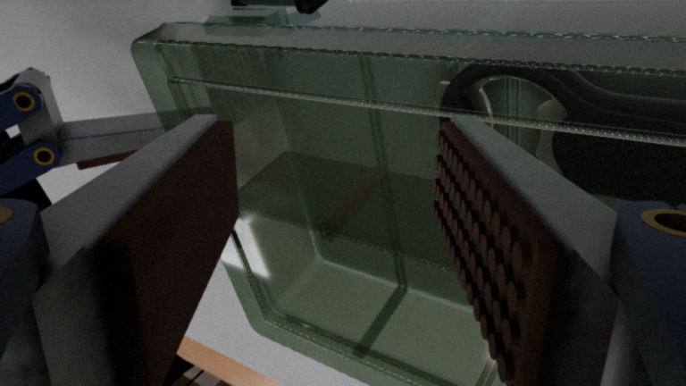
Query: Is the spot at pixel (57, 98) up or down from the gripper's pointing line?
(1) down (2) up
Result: (1) down
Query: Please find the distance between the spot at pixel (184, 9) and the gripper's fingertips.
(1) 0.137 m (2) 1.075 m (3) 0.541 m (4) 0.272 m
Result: (1) 0.137 m
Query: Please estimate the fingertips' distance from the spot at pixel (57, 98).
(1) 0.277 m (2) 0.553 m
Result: (1) 0.277 m
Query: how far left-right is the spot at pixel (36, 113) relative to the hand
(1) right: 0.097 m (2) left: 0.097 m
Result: (2) left: 0.097 m
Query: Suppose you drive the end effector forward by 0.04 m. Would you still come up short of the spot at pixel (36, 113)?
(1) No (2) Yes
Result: (2) Yes
